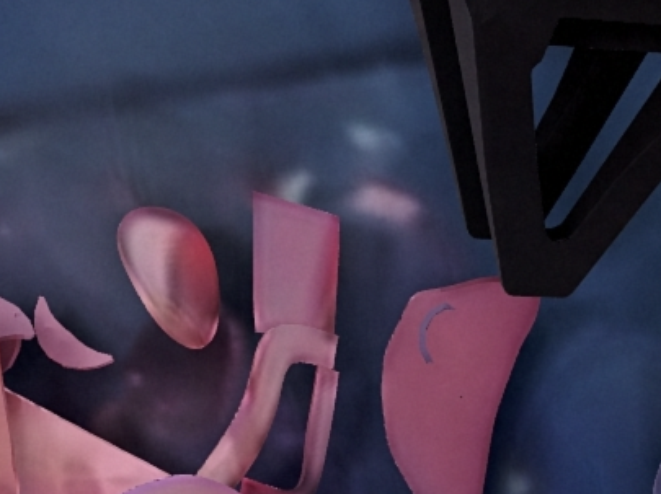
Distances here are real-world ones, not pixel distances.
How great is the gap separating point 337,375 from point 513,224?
0.07 meters

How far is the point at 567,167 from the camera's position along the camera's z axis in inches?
21.12

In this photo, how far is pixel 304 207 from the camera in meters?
0.56

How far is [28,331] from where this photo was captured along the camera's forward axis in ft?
1.84

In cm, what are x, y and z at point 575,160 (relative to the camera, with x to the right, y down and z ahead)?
(5.1, -1.8, 53.6)

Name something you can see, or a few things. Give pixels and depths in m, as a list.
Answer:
- curved pink scrap [430, 419]: 0.549 m

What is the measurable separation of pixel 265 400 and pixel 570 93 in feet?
0.30

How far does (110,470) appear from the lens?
54.8 centimetres

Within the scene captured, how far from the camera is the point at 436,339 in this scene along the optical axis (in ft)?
1.79

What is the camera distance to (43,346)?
1.866 ft

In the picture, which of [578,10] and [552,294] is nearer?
[578,10]

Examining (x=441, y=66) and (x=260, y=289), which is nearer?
(x=441, y=66)

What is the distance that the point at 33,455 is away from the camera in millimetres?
550

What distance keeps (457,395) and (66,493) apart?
0.282 feet

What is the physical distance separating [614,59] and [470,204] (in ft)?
0.14

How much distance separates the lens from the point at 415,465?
21.56 inches

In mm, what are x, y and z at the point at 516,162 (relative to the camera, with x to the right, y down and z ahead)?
(36, -16, 495)
